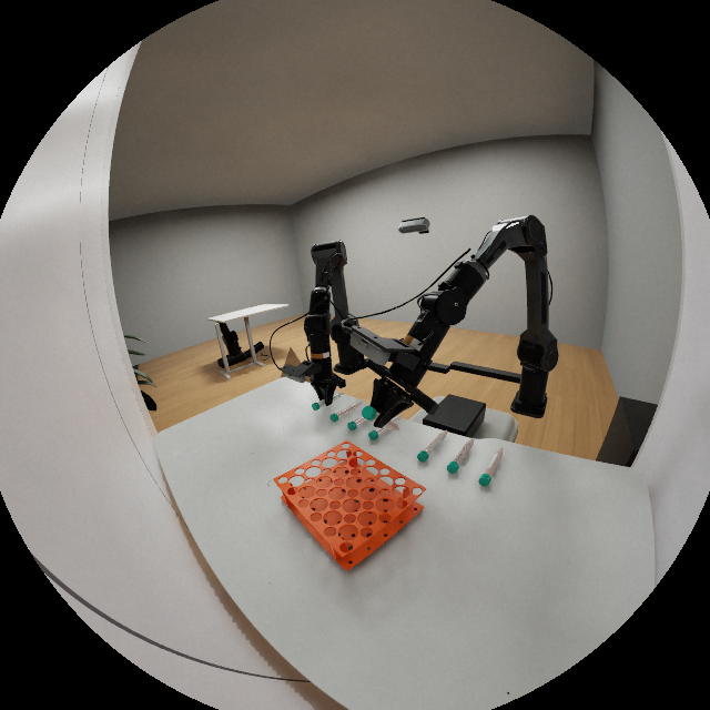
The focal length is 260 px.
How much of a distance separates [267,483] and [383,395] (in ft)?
1.00

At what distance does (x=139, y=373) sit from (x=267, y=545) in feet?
4.04

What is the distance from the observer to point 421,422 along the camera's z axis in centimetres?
114.9

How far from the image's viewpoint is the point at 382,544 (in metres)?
0.33

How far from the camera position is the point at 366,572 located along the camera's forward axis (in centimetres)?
28.6

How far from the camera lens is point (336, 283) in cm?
83.6

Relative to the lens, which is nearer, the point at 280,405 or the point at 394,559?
the point at 394,559

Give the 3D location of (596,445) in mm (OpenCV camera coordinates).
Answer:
(1666, 624, 1185)

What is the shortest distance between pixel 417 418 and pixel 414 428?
1.915 feet

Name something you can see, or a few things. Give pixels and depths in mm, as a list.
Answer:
- orange test tube rack [325,503]: 419 mm

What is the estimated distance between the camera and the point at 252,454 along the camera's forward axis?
1.883 feet

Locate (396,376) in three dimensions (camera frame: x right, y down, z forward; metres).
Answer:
(0.066, 0.035, 0.414)

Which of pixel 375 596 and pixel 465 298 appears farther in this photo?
pixel 465 298

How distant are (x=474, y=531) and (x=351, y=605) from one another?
220 mm

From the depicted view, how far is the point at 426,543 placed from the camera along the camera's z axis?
0.32m

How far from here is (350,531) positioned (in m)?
0.35

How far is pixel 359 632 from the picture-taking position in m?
0.19

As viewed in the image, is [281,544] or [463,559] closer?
[463,559]
